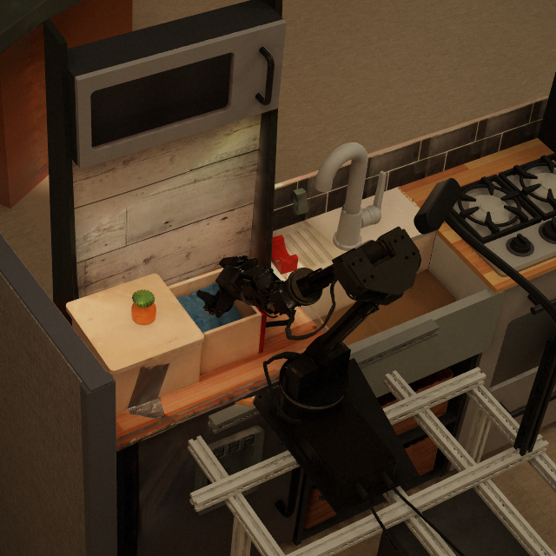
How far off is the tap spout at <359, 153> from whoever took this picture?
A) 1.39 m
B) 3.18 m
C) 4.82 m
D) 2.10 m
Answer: D)
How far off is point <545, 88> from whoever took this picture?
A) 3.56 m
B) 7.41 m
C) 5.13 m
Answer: A)
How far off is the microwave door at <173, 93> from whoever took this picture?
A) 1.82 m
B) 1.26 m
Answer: A)
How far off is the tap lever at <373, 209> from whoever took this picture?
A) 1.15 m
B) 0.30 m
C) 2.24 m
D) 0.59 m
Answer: C)
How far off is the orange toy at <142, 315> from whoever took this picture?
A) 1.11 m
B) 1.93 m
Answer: B)
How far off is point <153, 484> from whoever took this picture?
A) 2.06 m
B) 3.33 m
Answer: A)
